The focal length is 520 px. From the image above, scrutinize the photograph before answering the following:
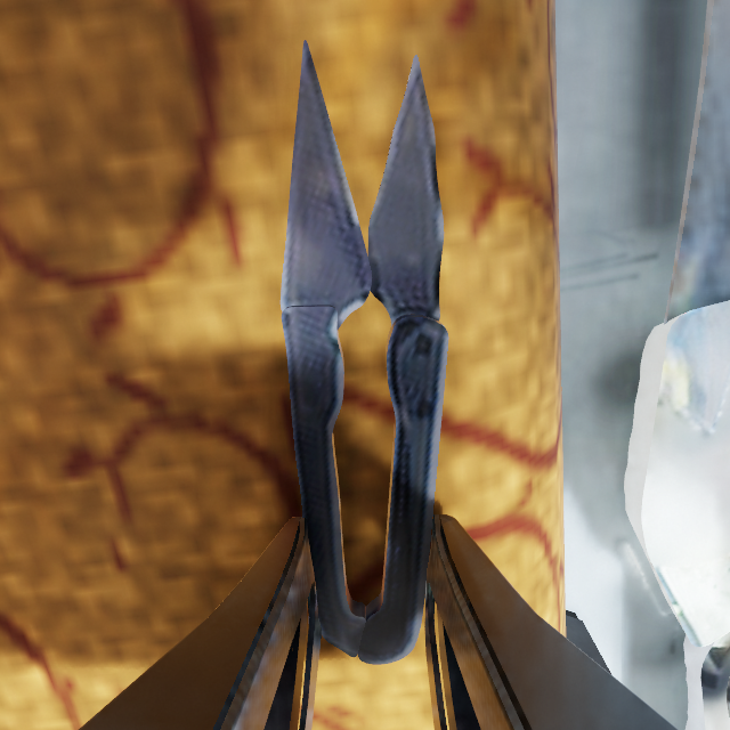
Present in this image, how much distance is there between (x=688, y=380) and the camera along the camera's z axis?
303 mm

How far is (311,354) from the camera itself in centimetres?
8.9

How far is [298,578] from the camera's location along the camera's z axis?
0.080 m

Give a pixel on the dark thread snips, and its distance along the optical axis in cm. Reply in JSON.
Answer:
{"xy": [329, 264], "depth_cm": 8.6}

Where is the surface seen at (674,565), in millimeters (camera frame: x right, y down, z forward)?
(203, 131, 338)

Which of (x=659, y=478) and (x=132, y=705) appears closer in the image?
(x=132, y=705)

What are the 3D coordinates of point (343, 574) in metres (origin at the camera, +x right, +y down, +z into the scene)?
(-0.004, 0.041, 0.102)

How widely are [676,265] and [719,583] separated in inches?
8.33

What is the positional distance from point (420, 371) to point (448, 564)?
0.104ft

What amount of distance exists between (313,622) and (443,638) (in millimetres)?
23

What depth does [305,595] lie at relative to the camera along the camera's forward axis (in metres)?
0.084

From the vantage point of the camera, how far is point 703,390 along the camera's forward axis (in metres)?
0.304

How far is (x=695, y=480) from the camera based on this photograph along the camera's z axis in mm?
319

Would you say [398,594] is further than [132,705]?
Yes

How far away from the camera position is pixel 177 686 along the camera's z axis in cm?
5.3

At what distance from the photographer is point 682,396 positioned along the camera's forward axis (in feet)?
1.002

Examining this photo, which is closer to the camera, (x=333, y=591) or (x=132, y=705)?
(x=132, y=705)
